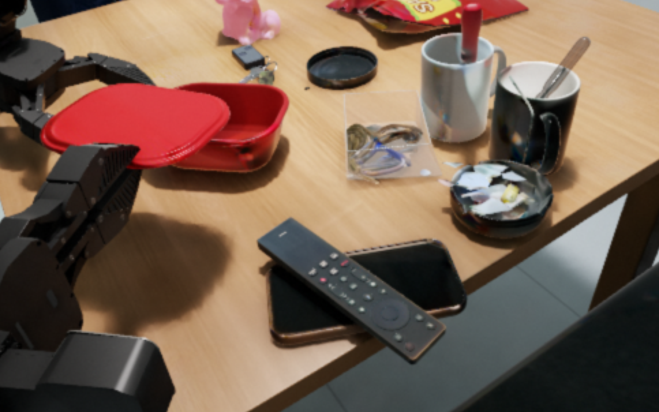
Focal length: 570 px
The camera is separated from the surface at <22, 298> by 30.7 cm.
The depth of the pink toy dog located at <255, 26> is 88.2 cm.
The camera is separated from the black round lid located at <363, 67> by 80.0 cm.
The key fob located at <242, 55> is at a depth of 83.9 cm.
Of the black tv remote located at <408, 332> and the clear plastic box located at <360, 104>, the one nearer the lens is the black tv remote.
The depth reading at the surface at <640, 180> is 60.3 cm.
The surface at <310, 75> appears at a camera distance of 77.5 cm.
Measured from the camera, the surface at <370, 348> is 46.8 cm away.
